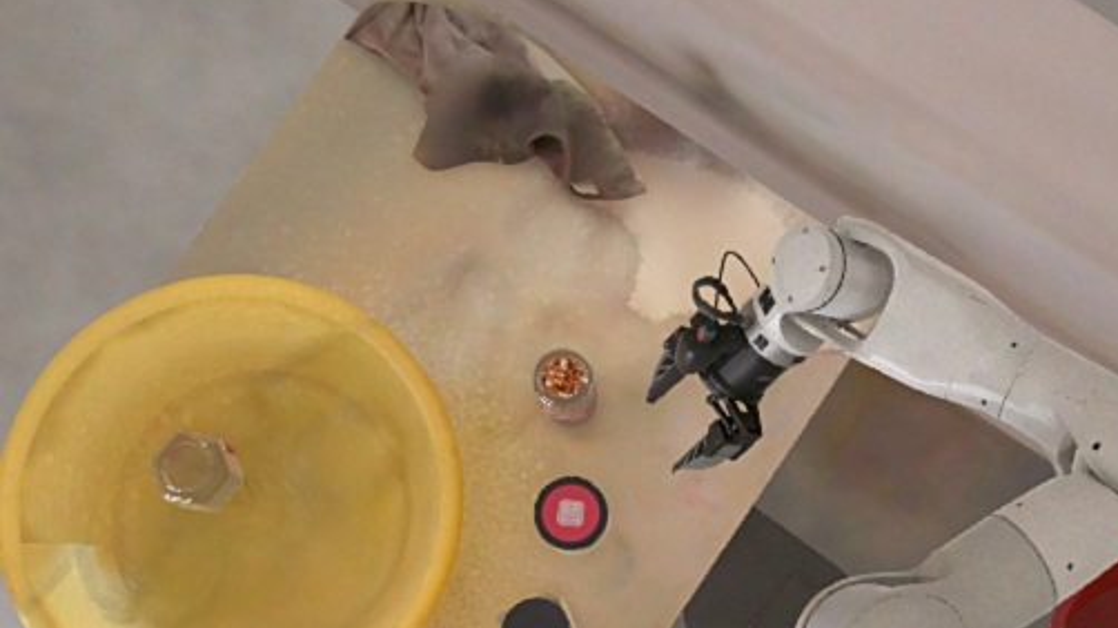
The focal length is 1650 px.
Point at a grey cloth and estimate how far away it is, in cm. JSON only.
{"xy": [493, 70], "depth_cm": 189.0}
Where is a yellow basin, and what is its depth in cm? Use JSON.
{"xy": [286, 591], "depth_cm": 182.6}
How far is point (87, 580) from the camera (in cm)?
176.8
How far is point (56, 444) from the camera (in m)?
1.74
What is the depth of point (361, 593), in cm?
182.8
